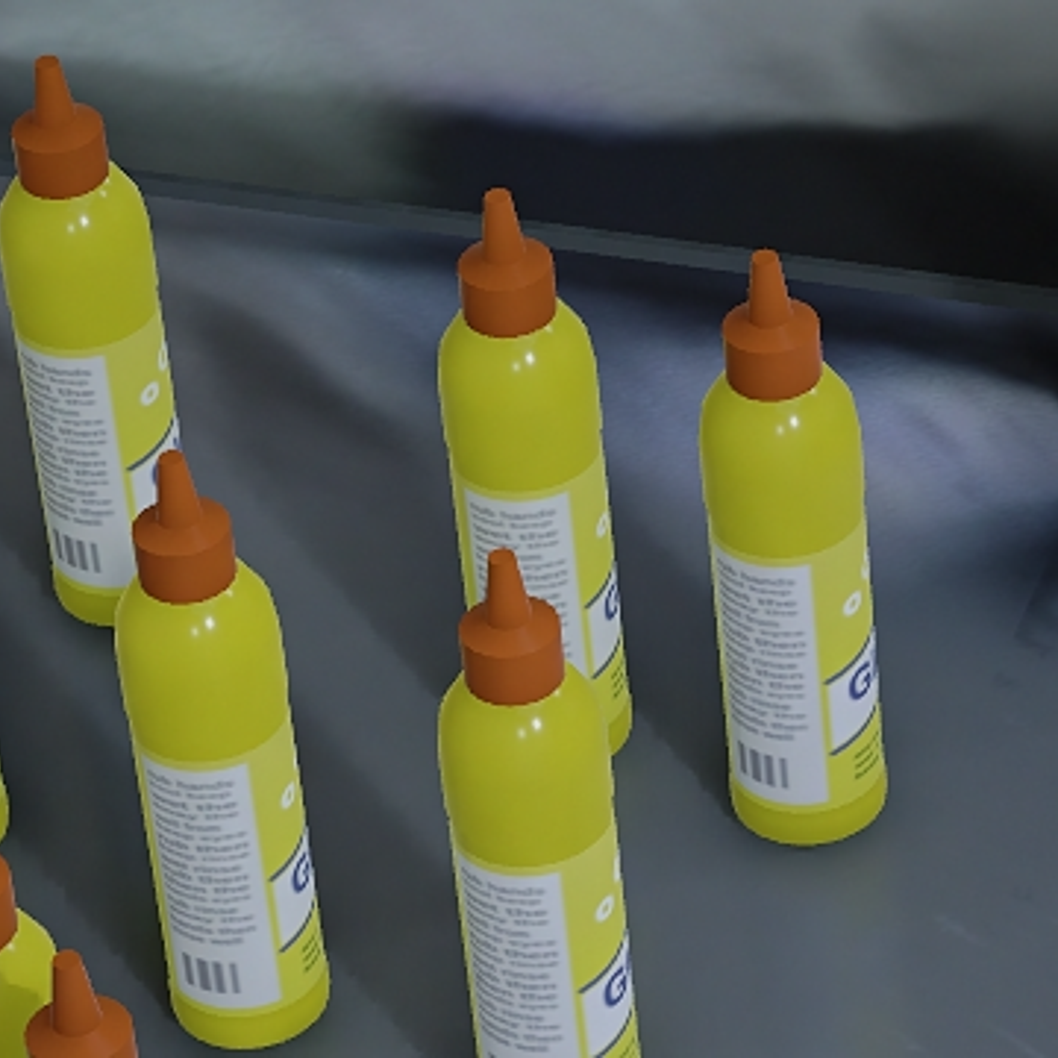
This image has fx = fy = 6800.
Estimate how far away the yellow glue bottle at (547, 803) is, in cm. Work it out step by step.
True span ~ 2.6 cm
Endpoints: (447, 815), (610, 797)
Apparent span = sqrt((610 - 447)**2 + (815 - 797)**2) = 164 px
Distance from the camera = focal length * true span / apparent span = 6800 * 2.6 / 164 = 107.8 cm
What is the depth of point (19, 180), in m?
1.210
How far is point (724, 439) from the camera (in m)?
1.139
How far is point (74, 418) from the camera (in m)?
1.227
